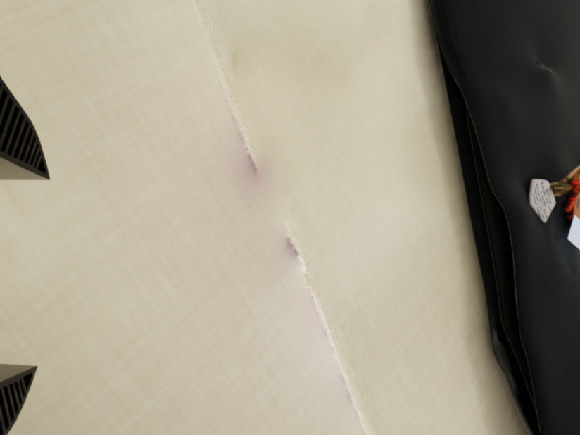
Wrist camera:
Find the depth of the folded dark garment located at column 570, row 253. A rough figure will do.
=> about 61 cm
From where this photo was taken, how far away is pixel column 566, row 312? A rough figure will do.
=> about 59 cm
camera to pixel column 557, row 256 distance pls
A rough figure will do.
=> about 57 cm
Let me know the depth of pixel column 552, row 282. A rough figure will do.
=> about 57 cm
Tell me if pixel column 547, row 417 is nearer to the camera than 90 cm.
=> yes
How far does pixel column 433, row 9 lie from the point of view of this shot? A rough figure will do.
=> about 51 cm
